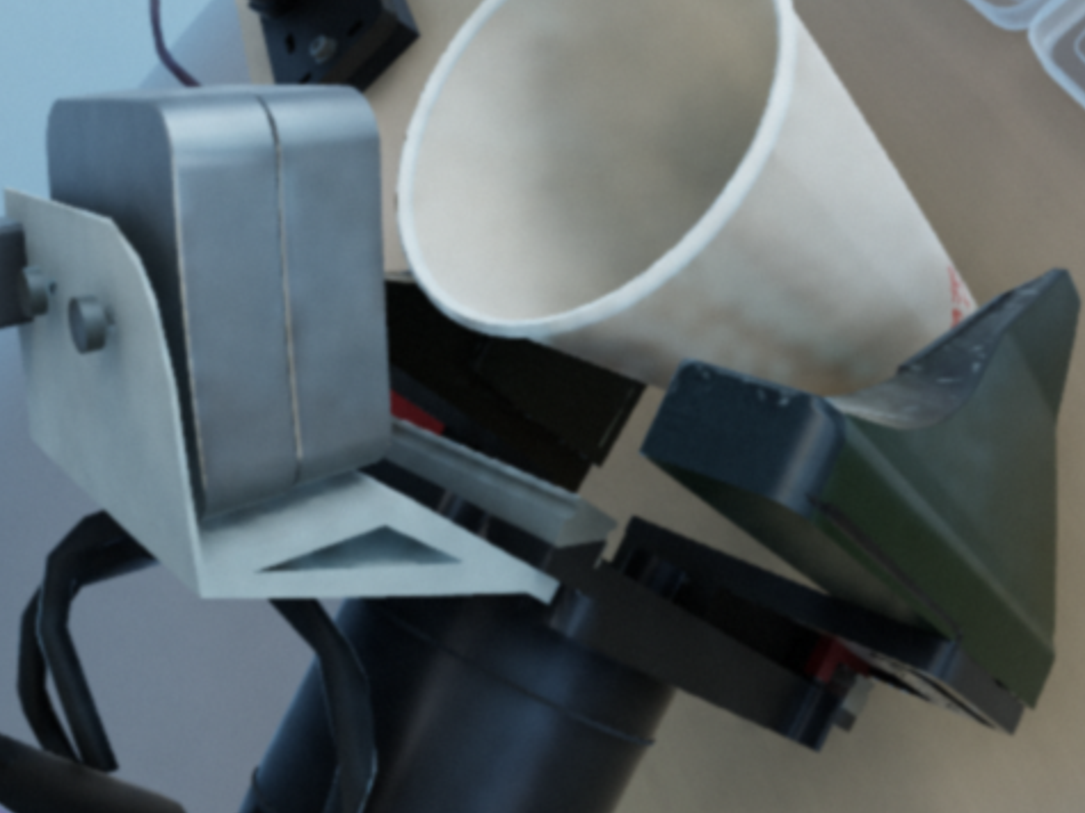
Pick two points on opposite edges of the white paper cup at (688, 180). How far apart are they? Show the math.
Physical span ≈ 7.0 cm
Edge pixels: (452, 319), (845, 88)
Apparent span = √((845 - 452)² + (319 - 88)²) = 456 px
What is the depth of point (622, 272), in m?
0.23
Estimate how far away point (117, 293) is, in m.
0.09
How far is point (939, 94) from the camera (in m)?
0.32
